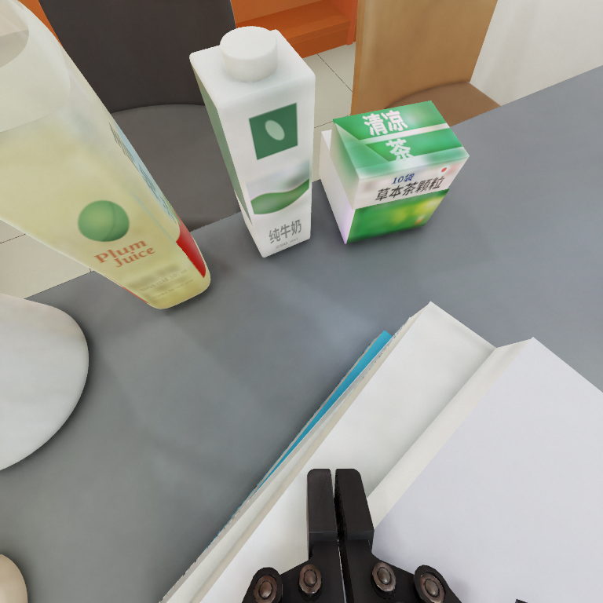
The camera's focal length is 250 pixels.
On the wrist cam picture, the point at <271, 104> is away from where the fingers aim, vertically, by 14.1 centimetres up.
For a straight-on approach to the herbal tea box at <414, 152>, shift the end effector 6.9 centimetres right and 13.3 centimetres up.
The left-right offset of the point at <271, 104> with respect to the end effector is 2.5 centimetres left.
Measured against the claw, the point at <74, 425> lies left.
Counting only the direction the gripper points, the herbal tea box at <414, 152> is ahead of the jaw tips by 13.4 centimetres.
